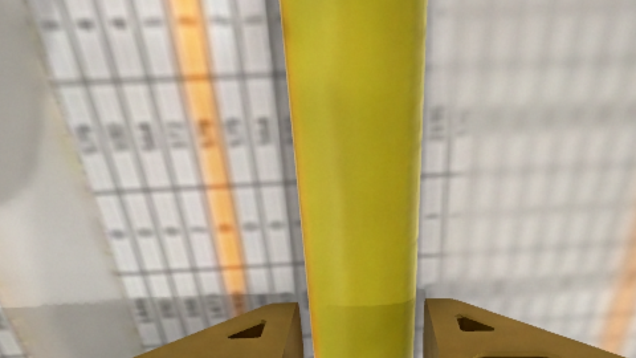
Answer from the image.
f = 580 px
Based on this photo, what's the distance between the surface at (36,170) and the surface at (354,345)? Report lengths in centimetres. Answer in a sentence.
The distance separating the surface at (36,170) and the surface at (354,345) is roughly 5.3 centimeters.
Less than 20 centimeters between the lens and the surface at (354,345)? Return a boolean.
true
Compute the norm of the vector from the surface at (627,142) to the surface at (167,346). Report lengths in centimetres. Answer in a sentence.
Between the surface at (627,142) and the surface at (167,346), the distance is 6.9 centimeters.
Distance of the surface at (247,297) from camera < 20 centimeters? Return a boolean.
true
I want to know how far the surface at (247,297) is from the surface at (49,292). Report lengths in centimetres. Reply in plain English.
Straight-line distance, the surface at (247,297) to the surface at (49,292): 3.0 centimeters.
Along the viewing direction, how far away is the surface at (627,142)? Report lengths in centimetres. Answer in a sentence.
From where the picture was taken, the surface at (627,142) is about 7.9 centimeters away.
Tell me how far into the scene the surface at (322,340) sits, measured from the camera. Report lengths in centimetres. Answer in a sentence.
The depth of the surface at (322,340) is 9.3 centimeters.
